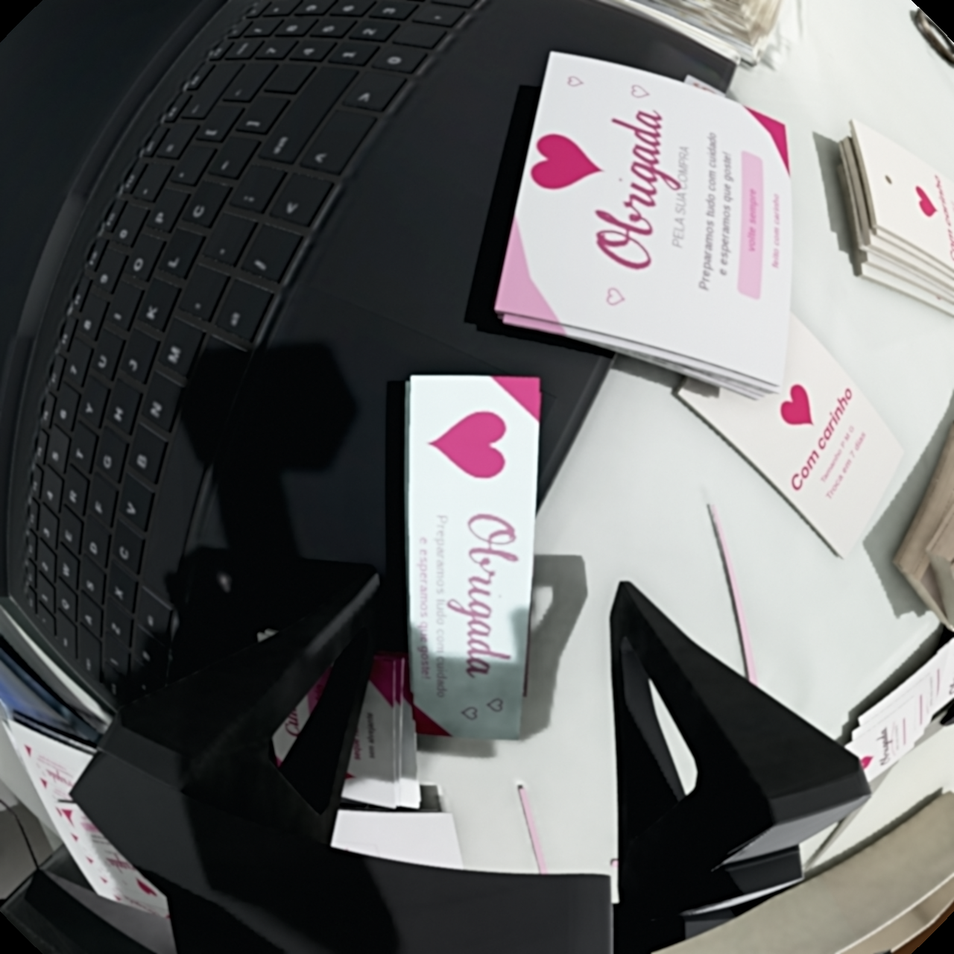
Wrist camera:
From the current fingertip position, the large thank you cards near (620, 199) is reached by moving 2.6 cm to the right, 9.7 cm up and 2.6 cm forward.
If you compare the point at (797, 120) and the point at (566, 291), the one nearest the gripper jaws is the point at (566, 291).
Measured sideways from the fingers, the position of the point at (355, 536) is 3.9 cm to the left.
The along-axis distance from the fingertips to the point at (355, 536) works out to 0.7 cm.
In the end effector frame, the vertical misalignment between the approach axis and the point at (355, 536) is 1.1 cm up.
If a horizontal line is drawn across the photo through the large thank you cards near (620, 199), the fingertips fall below it.
